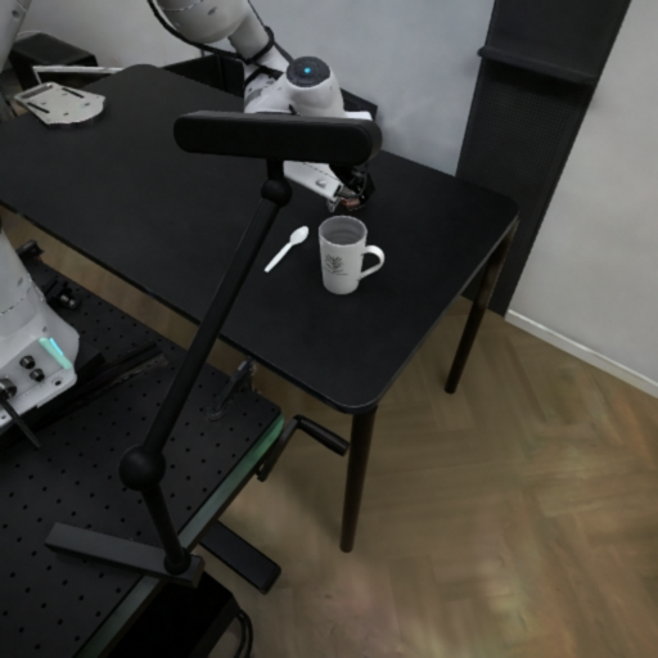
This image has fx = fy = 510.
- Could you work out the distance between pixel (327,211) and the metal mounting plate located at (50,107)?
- Straight line: 87.8 cm.
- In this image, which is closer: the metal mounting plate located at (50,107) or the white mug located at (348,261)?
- That would be the white mug.
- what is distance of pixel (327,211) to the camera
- Pixel (327,211) sits about 114.5 cm away.
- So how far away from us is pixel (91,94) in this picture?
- It's about 145.9 cm away.
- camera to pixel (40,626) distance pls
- It's about 58.7 cm away.
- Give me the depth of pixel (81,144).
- About 132.1 cm from the camera.
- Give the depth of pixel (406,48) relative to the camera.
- Pixel (406,48) sits about 153.6 cm away.
